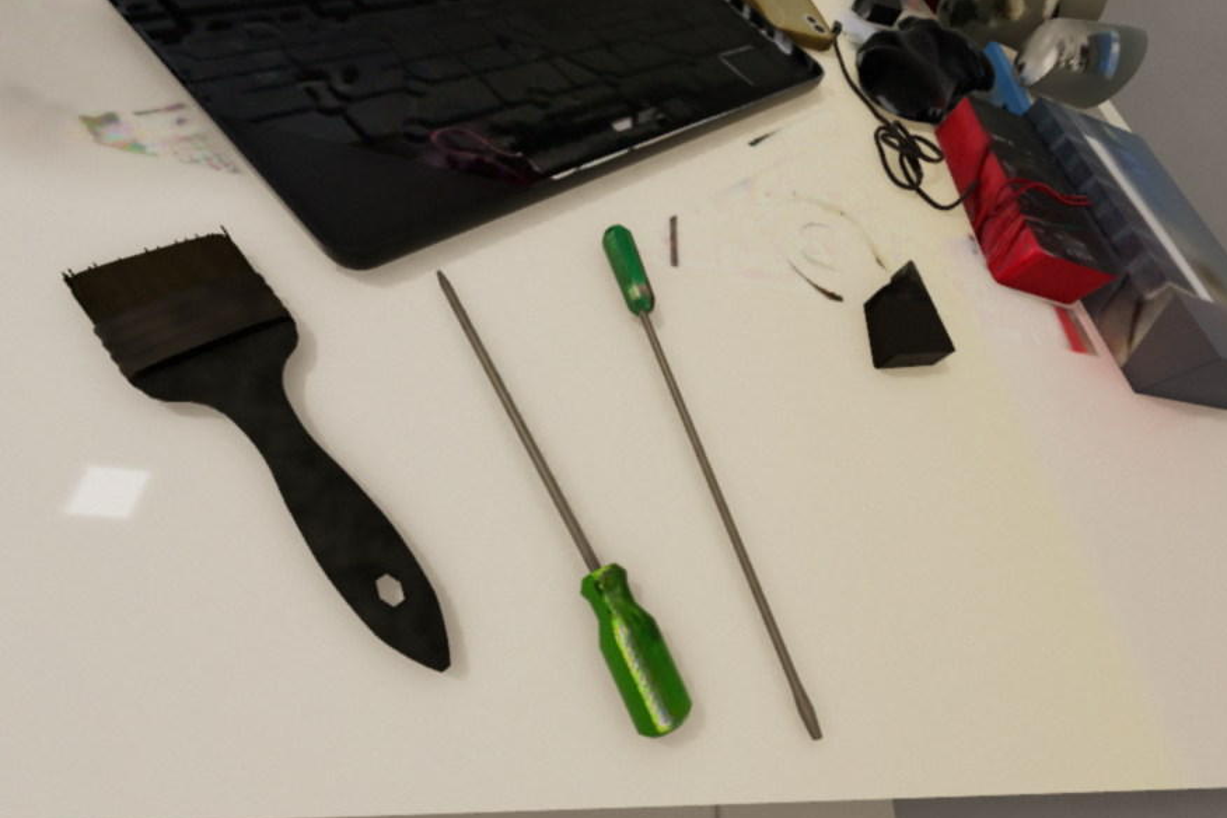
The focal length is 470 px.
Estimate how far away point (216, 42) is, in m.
0.229
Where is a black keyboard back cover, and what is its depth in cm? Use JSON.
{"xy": [464, 48], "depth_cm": 27.9}
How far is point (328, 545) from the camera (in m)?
0.151
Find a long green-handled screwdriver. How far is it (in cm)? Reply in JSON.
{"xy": [629, 279], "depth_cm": 23.1}
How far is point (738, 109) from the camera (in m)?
0.324
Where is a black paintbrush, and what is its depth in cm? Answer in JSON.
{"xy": [198, 318], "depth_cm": 16.6}
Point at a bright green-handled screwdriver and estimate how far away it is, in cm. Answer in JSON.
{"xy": [635, 645], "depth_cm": 15.3}
